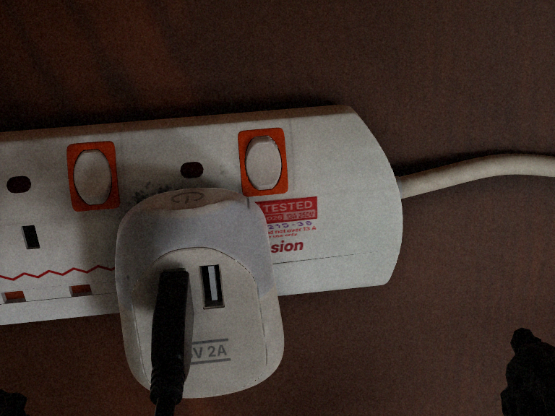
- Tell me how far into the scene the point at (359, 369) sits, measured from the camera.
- The point at (359, 369) sits about 25.3 centimetres away.
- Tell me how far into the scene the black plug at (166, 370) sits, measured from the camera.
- The black plug at (166, 370) sits about 12.7 centimetres away.
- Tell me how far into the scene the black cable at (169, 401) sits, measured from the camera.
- The black cable at (169, 401) sits about 12.3 centimetres away.
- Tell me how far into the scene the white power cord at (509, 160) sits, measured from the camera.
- The white power cord at (509, 160) sits about 21.2 centimetres away.
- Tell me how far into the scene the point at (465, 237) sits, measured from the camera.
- The point at (465, 237) sits about 23.2 centimetres away.
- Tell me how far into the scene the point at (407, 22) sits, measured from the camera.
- The point at (407, 22) sits about 19.5 centimetres away.
